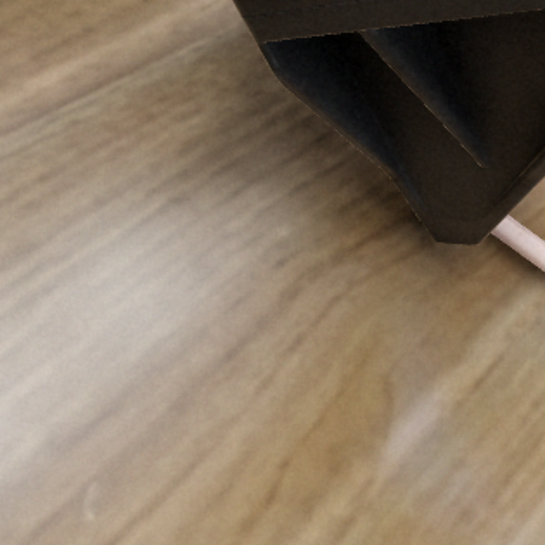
Give me the depth of the spot at pixel (476,256). Measure in cm. 18.3 cm.
Give the depth of the spot at pixel (343,319) relative to the camera. Measure in cm. 16.6 cm.
Measure how far the spot at pixel (82,21) and the spot at pixel (530,455) are from each other. Measure in cm. 14.2 cm.
Estimate the camera's range to the spot at pixel (352,461). Measure in cm. 15.6 cm.
What's the camera depth reading for the spot at pixel (82,21) in cm? 17.0 cm.
what is distance of the spot at pixel (319,447) to the camera
Measure in cm. 15.5 cm.
